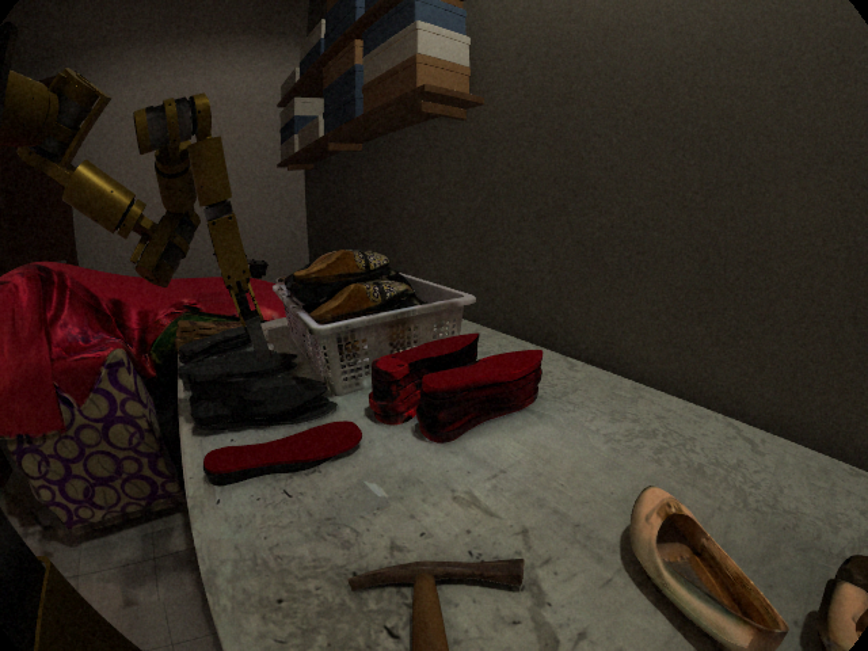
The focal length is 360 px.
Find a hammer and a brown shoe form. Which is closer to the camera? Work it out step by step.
Hammer: pixel (426, 629), depth ≈ 21.9 cm
Brown shoe form: pixel (341, 262), depth ≈ 66.3 cm
Depths: 21.9 < 66.3
Closer: hammer
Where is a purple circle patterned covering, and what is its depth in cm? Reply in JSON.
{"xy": [103, 476], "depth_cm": 75.5}
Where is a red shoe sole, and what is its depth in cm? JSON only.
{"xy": [289, 448], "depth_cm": 46.5}
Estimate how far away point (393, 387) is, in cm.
54.3
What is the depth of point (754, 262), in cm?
42.7
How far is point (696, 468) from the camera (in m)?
0.40
